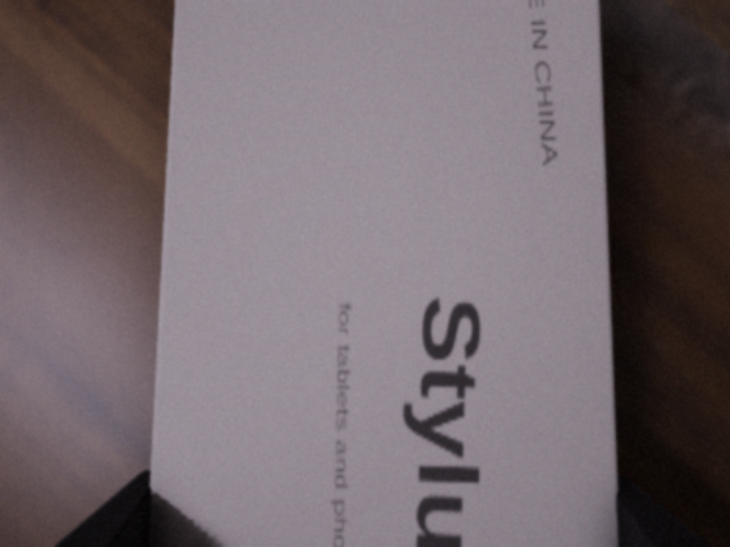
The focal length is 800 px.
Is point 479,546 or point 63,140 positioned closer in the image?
point 479,546

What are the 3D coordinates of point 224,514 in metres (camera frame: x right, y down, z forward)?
(-0.017, 0.029, 0.098)

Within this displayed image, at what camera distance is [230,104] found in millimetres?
107

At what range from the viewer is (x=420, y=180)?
0.105 m

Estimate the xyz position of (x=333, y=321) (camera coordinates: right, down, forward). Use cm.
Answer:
(-0.4, 0.6, 10.2)

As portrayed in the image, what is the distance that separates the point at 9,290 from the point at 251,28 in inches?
3.01

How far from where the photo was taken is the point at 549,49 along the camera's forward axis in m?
0.108

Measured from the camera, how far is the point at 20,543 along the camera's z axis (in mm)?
146

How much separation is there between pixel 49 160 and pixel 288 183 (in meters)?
0.072

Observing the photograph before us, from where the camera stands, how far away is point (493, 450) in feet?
0.326

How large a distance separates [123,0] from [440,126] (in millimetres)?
85

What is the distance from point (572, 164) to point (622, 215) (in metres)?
0.051

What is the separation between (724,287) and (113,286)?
11.4 centimetres

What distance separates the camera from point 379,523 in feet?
0.322

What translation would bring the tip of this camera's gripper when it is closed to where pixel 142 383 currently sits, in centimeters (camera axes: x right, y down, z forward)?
(-4.4, -1.1, 4.0)

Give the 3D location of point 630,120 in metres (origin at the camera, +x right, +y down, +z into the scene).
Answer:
(0.051, -0.029, 0.153)

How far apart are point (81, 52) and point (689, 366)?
0.428 feet

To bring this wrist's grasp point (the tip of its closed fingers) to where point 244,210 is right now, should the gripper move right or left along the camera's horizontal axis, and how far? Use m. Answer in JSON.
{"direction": "left", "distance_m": 0.018}

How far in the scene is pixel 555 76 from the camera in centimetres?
10.7

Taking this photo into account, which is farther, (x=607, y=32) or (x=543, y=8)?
(x=607, y=32)

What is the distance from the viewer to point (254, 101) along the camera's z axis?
0.107m

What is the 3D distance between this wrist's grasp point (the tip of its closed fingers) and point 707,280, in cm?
8.0

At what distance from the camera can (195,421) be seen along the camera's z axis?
0.329 ft
